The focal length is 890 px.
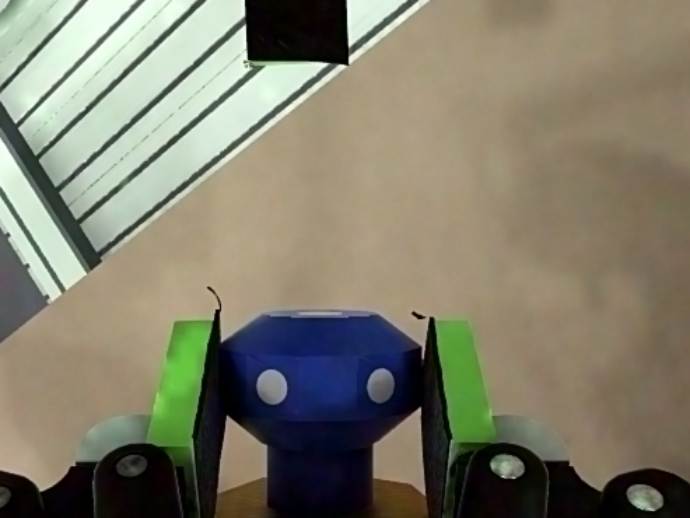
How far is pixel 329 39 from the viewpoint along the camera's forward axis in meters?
0.196

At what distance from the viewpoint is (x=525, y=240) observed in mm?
367

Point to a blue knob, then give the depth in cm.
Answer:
[350,381], 15.3 cm

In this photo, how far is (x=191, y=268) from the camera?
1.457 feet

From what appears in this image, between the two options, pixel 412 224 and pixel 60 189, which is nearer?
pixel 412 224

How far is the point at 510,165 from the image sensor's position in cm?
36.1

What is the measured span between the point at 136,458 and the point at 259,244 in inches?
11.55

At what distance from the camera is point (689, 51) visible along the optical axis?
1.054 ft

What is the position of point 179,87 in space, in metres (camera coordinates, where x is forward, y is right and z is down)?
(0.598, -0.113, -0.117)

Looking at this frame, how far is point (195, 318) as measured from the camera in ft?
1.481

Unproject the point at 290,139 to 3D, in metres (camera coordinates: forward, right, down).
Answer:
(0.400, -0.025, -0.055)

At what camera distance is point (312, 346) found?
0.154 meters

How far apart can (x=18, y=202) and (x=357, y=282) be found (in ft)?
1.212

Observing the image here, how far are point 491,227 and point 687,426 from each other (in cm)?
11.1

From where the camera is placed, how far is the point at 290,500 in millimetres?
163
